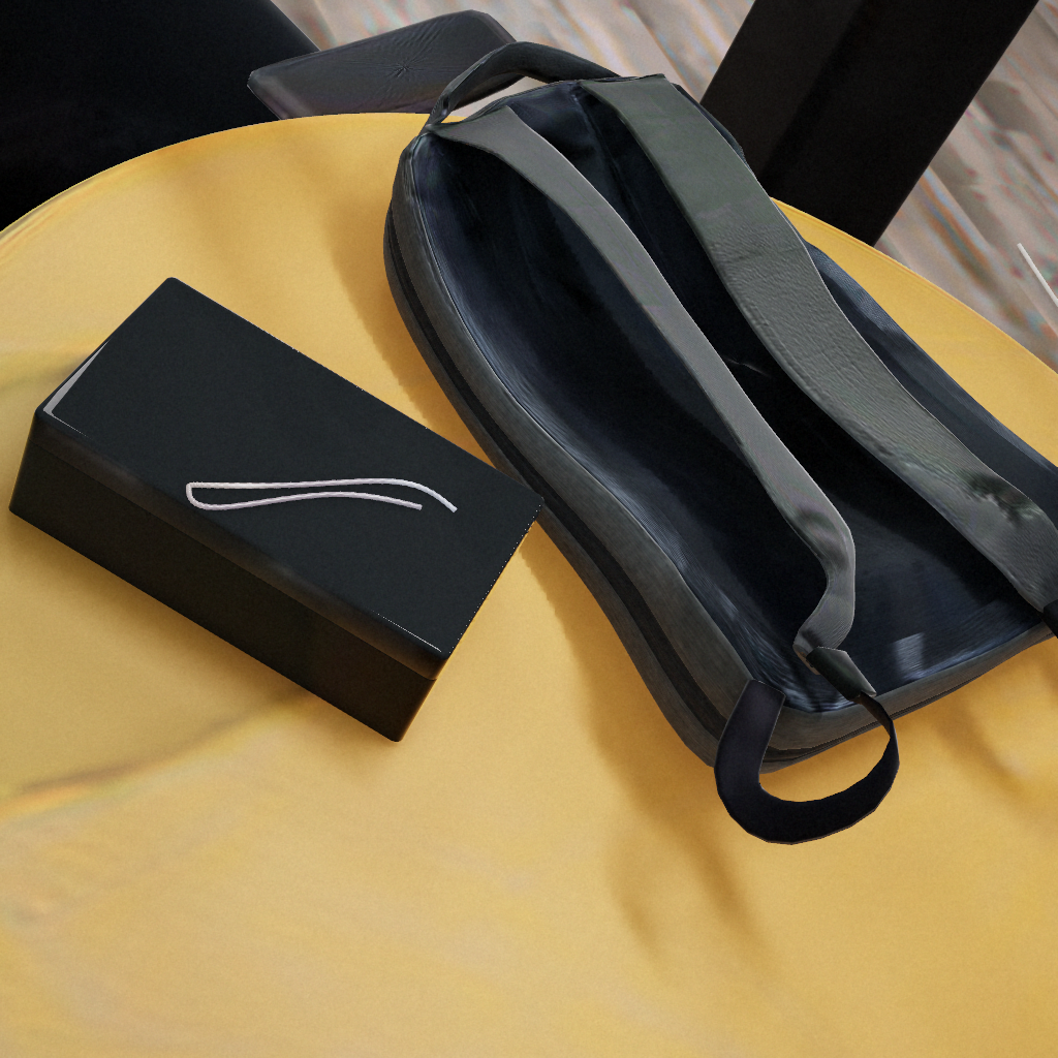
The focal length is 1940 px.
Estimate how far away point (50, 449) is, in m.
0.989
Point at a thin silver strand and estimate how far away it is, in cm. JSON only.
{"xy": [350, 483], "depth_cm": 102.4}
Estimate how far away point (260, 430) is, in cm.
102.6
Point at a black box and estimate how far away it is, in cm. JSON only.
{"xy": [181, 386], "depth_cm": 102.5}
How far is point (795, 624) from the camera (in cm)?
105.8
